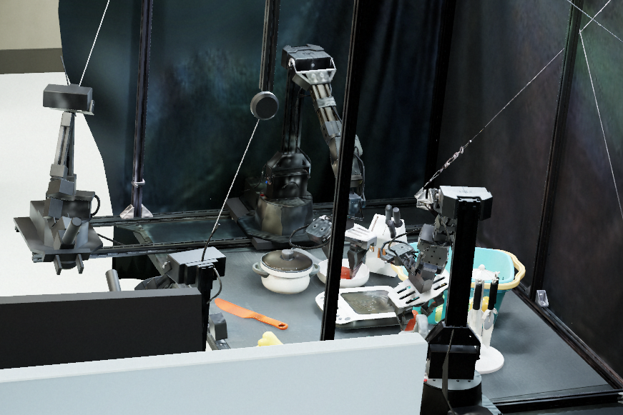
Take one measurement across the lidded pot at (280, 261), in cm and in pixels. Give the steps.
True span ≈ 11.4 cm
Endpoints: (261, 261), (312, 261)
Apparent span = 312 - 261 = 51 px
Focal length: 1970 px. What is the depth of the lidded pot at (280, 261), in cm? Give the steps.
Distance from the camera = focal length × true span / apparent span = 1970 × 11.4 / 51 = 440.4 cm
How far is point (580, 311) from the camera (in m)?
4.214
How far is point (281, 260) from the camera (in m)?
4.336
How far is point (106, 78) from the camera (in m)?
4.516
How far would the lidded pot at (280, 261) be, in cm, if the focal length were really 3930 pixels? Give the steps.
Distance from the camera = focal length × true span / apparent span = 3930 × 11.4 / 51 = 878.5 cm
